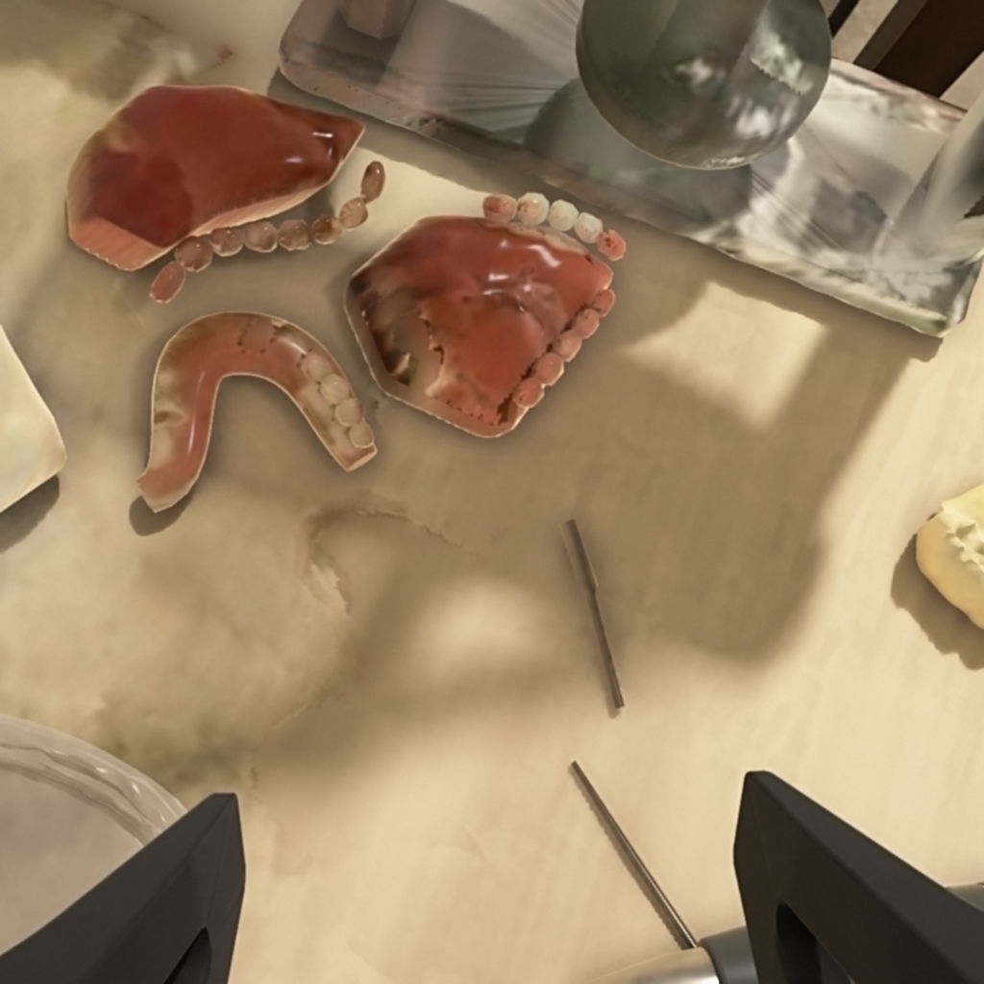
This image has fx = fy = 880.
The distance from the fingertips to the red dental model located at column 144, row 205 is 15.5 cm.
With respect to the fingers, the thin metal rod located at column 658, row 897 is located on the right.
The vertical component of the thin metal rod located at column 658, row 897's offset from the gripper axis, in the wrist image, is 8.0 cm down.
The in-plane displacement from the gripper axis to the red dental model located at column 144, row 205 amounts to 7.4 cm left and 6.2 cm up.
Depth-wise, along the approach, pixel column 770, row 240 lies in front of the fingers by 14.4 cm.
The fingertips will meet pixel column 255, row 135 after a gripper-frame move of 5.0 cm left, 7.6 cm up and 12.9 cm forward.
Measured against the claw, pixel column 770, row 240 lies right.
